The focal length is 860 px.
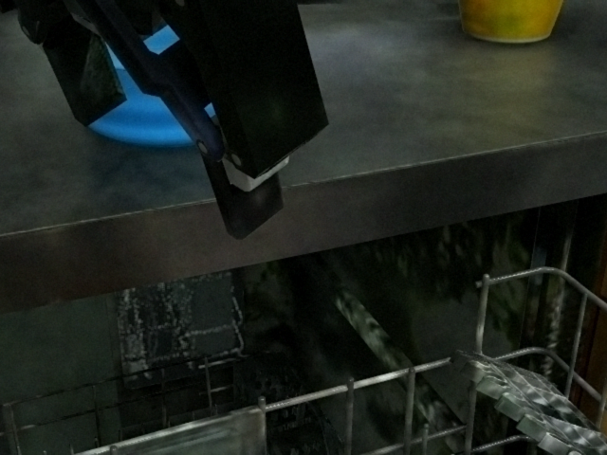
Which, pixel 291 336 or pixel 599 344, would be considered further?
pixel 291 336

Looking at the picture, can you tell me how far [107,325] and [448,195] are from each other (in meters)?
0.722

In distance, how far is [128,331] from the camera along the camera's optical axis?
43.29 inches

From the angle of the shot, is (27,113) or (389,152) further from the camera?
(27,113)

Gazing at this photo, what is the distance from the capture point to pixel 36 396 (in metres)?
1.036

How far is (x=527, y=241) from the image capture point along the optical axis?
1.943 feet

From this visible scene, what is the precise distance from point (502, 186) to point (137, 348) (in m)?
0.756

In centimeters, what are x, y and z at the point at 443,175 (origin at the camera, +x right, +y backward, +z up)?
(7.1, -43.7, 2.6)

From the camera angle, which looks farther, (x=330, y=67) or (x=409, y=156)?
(x=330, y=67)

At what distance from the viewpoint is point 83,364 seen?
3.571ft

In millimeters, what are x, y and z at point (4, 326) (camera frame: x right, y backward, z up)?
(-359, -1025, -119)

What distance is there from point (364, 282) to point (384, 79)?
377mm

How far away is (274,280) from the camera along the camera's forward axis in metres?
1.142

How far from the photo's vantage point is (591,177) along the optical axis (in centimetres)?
47.9

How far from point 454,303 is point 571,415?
21.1 cm

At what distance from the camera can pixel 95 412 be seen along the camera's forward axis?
107.4 cm

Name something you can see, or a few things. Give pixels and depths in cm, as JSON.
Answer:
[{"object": "dishwasher dish rack", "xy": [539, 400], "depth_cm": 50.8}]

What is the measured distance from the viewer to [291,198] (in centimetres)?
40.7
